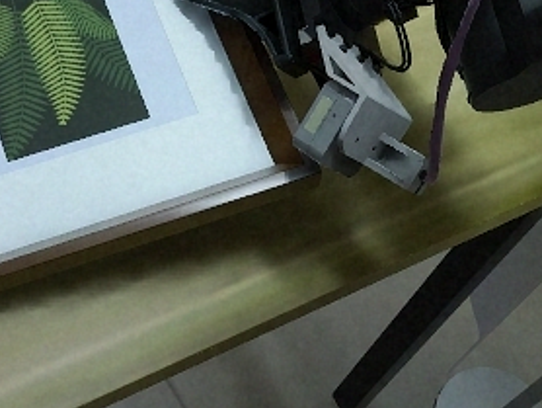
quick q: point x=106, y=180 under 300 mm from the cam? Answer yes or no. No.
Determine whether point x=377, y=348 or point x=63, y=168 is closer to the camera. Point x=63, y=168.
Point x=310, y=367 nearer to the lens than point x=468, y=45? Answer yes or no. No.
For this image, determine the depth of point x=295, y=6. Approximately 637 mm.
